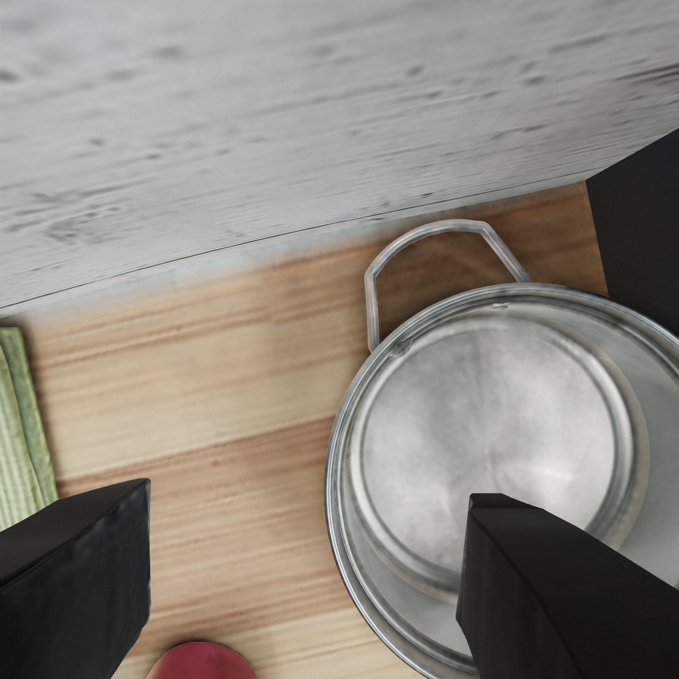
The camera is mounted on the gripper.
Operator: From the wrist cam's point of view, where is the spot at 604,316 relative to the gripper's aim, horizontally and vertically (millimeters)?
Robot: Right 68 mm, up 40 mm
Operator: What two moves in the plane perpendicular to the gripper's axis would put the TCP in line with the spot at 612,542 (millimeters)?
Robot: Right 87 mm, down 28 mm
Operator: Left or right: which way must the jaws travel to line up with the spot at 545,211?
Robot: Right
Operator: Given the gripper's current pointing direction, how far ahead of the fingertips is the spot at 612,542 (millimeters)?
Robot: 50 mm
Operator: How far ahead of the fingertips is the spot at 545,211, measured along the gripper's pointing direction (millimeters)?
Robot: 57 mm
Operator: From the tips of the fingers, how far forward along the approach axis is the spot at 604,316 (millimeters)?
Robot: 29 mm
